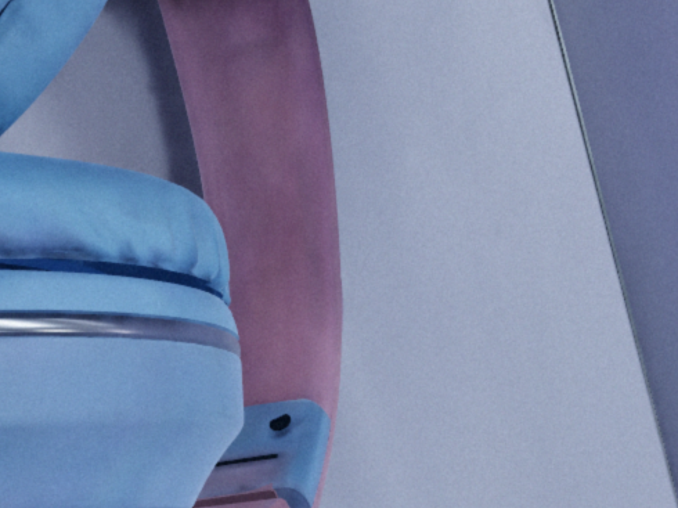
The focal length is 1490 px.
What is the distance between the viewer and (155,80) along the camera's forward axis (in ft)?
1.00

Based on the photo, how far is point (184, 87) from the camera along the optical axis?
0.964 feet

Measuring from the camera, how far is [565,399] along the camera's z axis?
1.536 feet

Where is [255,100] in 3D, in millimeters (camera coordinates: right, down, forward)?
(-16, -29, 286)

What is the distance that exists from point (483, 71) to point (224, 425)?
0.30m

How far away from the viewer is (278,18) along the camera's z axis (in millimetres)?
286

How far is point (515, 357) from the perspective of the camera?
440mm

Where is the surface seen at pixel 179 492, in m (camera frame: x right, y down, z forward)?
(-0.018, 0.027, 0.169)

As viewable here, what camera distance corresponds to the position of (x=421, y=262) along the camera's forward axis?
39.7 centimetres

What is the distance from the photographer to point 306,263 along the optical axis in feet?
0.91

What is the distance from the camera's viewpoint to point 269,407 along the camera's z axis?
0.851ft

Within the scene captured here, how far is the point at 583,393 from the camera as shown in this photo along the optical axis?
0.48m

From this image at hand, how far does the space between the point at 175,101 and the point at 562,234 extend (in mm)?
212

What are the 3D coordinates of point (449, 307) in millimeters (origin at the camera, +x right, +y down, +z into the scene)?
(30, 15, 407)
